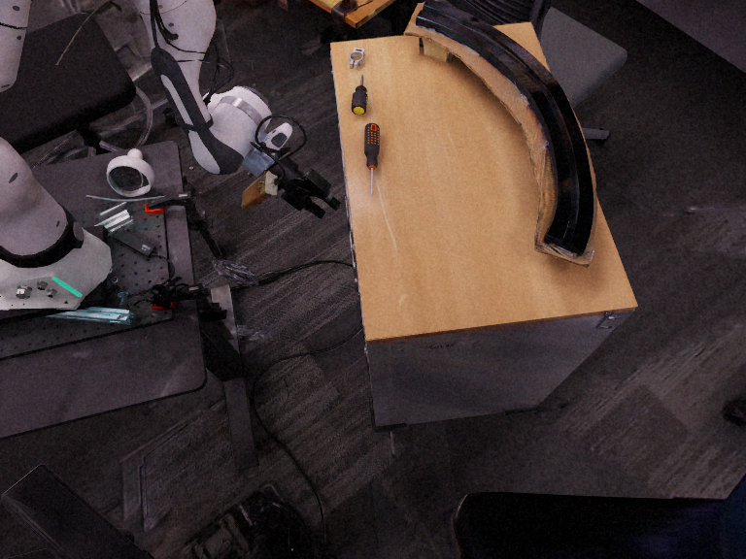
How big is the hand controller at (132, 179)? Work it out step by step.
Physical size ≈ 9.0 cm
Endpoints: (117, 157), (143, 193)
Size in pixels = √((143 − 117)² + (193 − 157)²) = 44 px
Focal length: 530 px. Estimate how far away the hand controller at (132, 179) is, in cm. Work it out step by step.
Distance from the camera = focal length × physical size ÷ size in pixels = 530 × 9.0 ÷ 44 = 108.4 cm
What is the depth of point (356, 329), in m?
1.826
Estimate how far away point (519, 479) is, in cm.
159.6
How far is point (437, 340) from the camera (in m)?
0.917
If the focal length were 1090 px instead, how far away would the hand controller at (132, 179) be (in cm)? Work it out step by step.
Distance from the camera = focal length × physical size ÷ size in pixels = 1090 × 9.0 ÷ 44 = 223.0 cm
